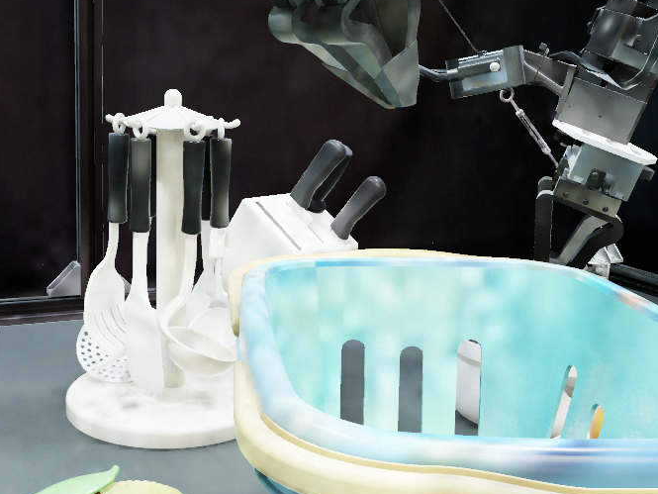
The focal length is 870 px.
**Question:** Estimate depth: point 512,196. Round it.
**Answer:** roughly 100 cm

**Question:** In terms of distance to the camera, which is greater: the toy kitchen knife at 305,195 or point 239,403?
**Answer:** the toy kitchen knife at 305,195

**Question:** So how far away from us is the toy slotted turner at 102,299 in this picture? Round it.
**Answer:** roughly 57 cm

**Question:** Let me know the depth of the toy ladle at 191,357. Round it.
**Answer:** roughly 53 cm

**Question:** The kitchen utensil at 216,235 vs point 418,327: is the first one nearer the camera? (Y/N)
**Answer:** N

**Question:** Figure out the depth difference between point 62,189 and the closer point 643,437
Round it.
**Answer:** roughly 41 cm

